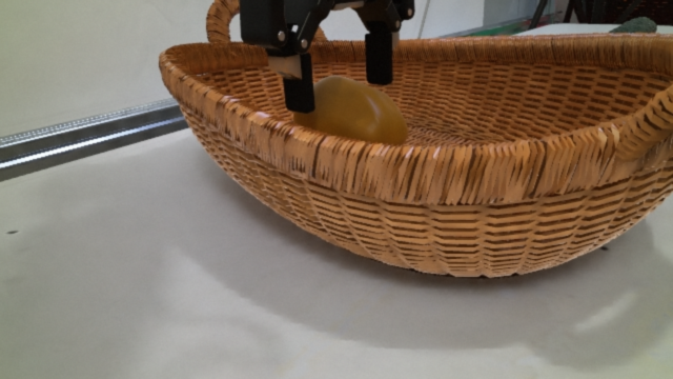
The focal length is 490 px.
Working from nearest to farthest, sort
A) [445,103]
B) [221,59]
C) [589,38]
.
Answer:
[589,38] → [221,59] → [445,103]

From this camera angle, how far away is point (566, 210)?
0.182 m

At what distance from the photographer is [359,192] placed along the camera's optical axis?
19.0 centimetres

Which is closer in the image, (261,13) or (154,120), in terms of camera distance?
(261,13)

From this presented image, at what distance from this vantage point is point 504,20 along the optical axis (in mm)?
1330

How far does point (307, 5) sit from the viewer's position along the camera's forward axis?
29.2 cm

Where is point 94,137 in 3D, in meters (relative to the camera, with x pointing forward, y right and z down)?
(0.578, -0.287, -0.062)

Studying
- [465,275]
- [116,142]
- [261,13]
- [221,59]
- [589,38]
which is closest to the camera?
[465,275]

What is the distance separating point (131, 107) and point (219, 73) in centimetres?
29.1

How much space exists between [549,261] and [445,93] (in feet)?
0.870

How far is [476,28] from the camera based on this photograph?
118.2 centimetres

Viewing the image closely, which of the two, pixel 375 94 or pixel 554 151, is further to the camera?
pixel 375 94

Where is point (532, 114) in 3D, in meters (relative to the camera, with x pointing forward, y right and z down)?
(0.371, 0.149, -0.057)

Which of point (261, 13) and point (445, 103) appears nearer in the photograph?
point (261, 13)

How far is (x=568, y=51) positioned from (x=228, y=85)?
10.41 inches

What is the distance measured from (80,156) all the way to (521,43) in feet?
1.613

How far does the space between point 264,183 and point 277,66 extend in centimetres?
9.0

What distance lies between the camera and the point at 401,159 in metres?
0.173

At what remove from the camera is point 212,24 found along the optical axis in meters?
0.406

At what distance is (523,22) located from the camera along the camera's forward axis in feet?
4.138

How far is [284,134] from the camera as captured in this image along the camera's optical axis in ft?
0.660

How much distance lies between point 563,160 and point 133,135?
0.552 meters

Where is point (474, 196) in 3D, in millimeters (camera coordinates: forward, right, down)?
(171, 48, 2)
